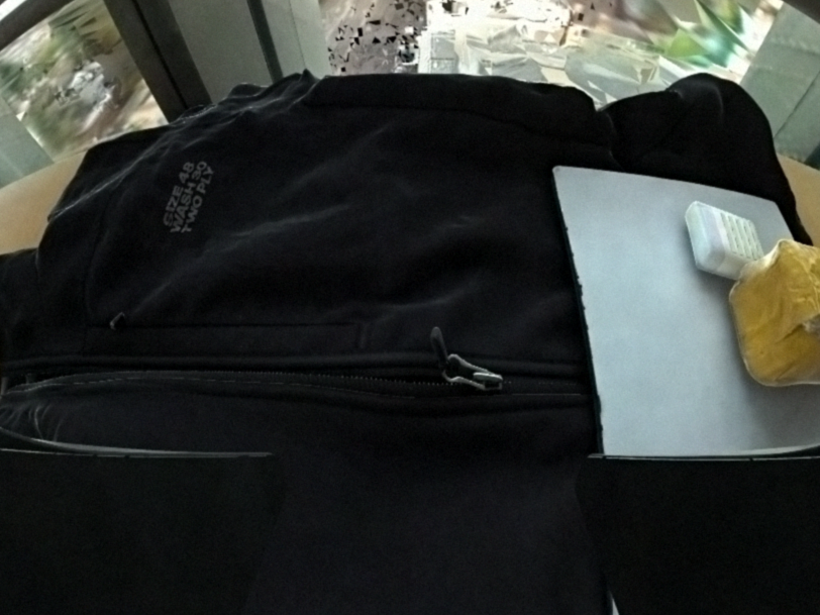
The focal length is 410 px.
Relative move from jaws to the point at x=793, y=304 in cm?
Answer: That's 16.4 cm to the right, 2.5 cm up and 5.9 cm forward.
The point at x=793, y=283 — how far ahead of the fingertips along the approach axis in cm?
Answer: 6.5 cm from the fingertips.
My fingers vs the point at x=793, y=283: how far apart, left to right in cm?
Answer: That's 16.5 cm to the right.
